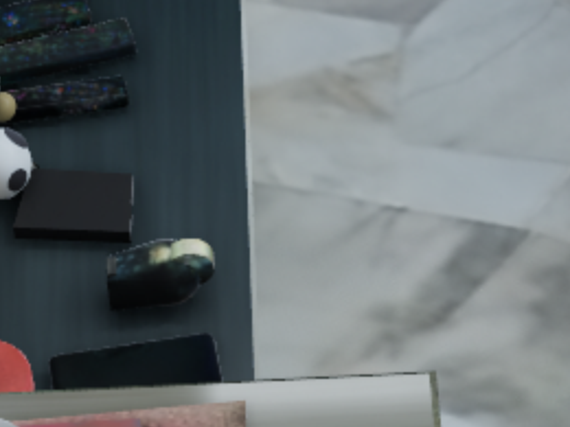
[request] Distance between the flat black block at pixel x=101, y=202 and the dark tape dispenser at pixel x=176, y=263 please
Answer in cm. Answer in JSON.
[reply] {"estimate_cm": 16}
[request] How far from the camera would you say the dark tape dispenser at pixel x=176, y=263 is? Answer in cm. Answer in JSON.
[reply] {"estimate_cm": 359}
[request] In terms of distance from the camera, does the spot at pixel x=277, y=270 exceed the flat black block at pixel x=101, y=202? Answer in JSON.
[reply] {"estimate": true}
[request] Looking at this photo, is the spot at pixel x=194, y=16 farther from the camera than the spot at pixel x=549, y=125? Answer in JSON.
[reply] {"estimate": false}
